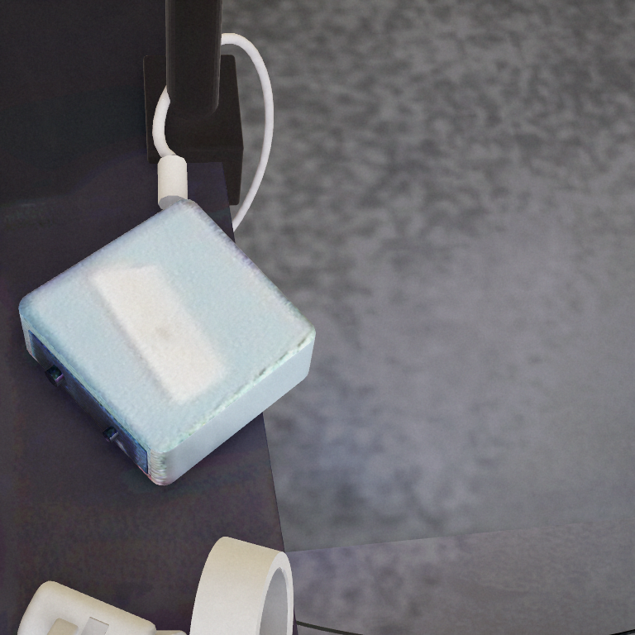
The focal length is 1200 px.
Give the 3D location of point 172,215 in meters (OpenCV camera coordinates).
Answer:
(-0.082, -0.058, 0.678)

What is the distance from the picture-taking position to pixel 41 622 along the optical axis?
559 mm

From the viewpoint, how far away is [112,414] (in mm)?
621

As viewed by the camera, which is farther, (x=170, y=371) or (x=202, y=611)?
(x=170, y=371)

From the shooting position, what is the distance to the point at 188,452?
0.627 metres

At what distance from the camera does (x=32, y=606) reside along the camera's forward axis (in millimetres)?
562

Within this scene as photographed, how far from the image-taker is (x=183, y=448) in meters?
0.617

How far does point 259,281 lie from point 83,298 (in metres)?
0.096

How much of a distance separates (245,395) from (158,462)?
0.057 metres

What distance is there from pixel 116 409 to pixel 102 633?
0.378 ft

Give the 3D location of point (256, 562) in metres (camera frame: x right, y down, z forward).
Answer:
(-0.028, 0.111, 0.545)

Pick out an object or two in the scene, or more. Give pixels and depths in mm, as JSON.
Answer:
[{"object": "blue box", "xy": [216, 336], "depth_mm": 641}]

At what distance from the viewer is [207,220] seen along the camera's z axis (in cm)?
67.9

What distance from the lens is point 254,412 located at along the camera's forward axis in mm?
658

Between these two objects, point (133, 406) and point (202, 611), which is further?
point (133, 406)

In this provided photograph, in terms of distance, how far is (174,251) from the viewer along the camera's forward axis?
0.666 metres

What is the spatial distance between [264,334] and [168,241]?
79 mm
